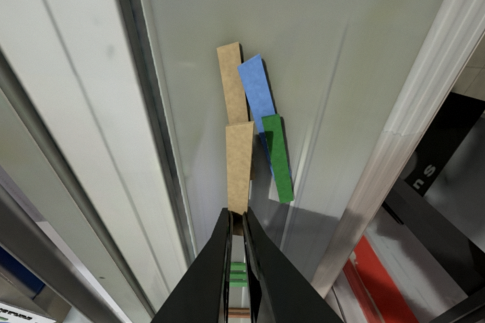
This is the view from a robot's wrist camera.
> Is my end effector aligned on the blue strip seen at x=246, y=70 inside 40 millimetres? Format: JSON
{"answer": false}
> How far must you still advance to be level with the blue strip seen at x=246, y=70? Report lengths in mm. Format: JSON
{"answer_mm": 20}
